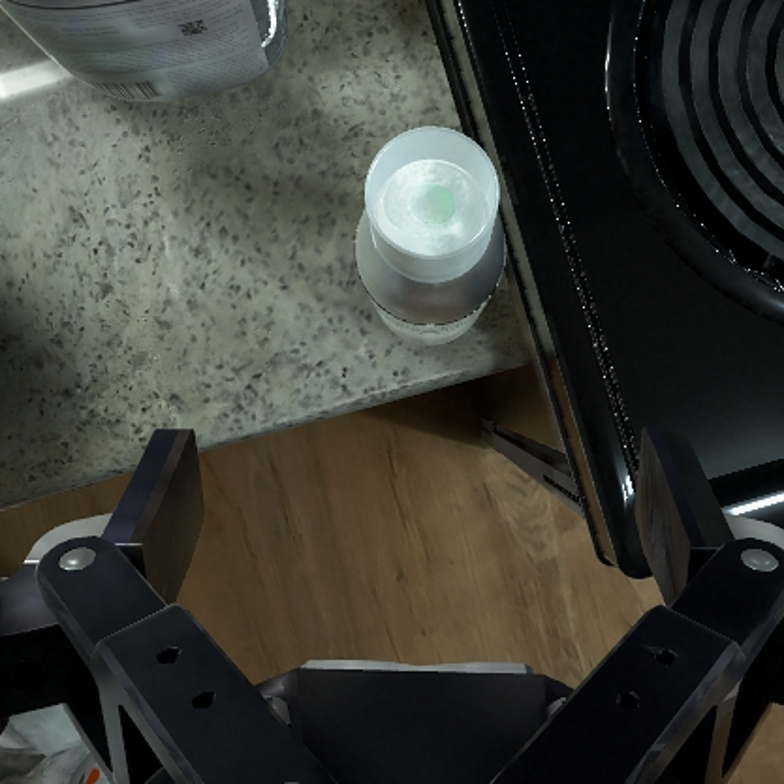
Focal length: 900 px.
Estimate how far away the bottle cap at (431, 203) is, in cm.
22.3
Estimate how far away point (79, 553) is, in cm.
13.2
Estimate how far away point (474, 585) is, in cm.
127.7
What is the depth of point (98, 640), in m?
0.12
